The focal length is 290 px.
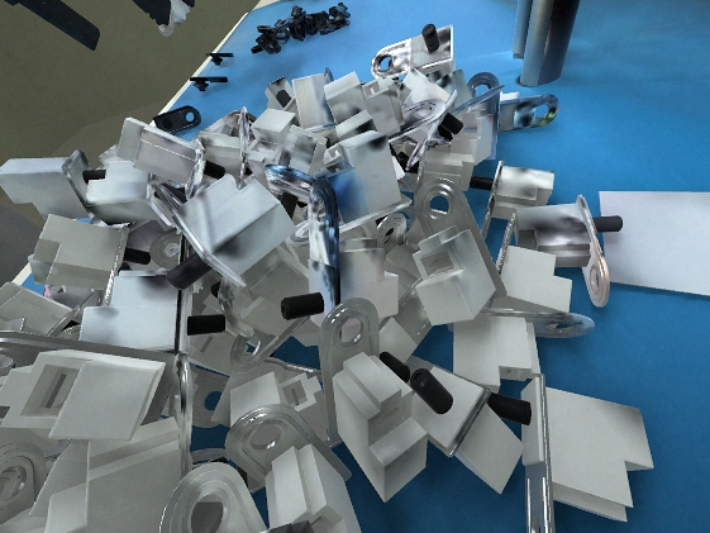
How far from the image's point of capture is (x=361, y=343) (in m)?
0.07

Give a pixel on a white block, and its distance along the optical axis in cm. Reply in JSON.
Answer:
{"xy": [351, 269], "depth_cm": 7.4}

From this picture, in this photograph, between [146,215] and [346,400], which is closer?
[346,400]

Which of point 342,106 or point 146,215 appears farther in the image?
point 146,215

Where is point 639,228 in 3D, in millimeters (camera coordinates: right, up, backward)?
(105, 14, -102)

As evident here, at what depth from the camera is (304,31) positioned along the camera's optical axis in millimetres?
399

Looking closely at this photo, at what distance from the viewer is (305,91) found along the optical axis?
0.347 ft

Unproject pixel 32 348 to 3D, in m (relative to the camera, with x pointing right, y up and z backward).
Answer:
(-0.072, -0.018, -0.067)

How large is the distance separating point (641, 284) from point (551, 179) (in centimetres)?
4.9

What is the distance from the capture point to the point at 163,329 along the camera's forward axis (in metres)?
0.08

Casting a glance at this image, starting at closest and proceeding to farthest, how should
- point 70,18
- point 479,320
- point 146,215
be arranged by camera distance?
point 479,320 → point 146,215 → point 70,18

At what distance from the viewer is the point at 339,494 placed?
72mm

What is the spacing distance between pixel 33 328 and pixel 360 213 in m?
0.12

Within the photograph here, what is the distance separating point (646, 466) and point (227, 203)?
11.2cm

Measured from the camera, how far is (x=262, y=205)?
71mm

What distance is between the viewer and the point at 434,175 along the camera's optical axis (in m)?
0.11

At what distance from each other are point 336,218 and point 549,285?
71 millimetres

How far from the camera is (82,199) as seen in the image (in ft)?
0.38
